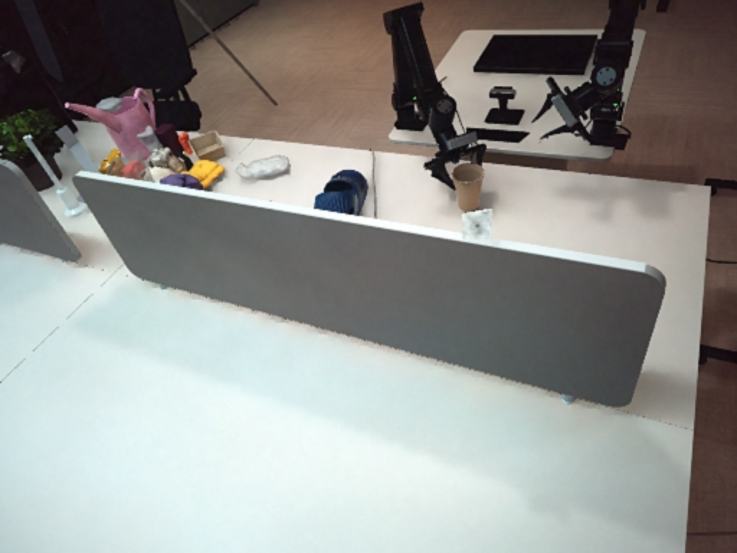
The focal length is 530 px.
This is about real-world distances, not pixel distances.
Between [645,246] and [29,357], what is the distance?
58.00 inches

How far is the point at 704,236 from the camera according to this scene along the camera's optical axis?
46.74 inches

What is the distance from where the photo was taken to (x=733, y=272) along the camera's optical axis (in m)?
2.038

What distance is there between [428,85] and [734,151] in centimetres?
199.3

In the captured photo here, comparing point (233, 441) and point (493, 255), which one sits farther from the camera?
point (233, 441)

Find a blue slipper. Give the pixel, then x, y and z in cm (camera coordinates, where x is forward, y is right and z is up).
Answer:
(356, 177), at (150.4, -3.5, 28.0)

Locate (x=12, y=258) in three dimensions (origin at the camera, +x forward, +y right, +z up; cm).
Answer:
(160.5, -107.9, 5.4)

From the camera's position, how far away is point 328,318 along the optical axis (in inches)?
44.17

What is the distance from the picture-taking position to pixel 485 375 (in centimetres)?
103.0

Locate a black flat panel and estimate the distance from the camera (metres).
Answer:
(557, 49), 1.874 metres

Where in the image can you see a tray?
[212, 143]

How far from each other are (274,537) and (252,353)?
0.406 meters

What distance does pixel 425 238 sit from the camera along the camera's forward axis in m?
0.834

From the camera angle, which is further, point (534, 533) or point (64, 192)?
point (64, 192)

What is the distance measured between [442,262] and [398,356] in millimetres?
313

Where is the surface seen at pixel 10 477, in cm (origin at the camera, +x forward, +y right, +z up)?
(105.1, -70.9, -39.8)

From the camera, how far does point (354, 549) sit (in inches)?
33.22

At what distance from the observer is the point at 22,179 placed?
1.299 meters

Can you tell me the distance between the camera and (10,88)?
6.262ft

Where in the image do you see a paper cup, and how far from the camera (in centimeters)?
(469,187), 130.8 centimeters
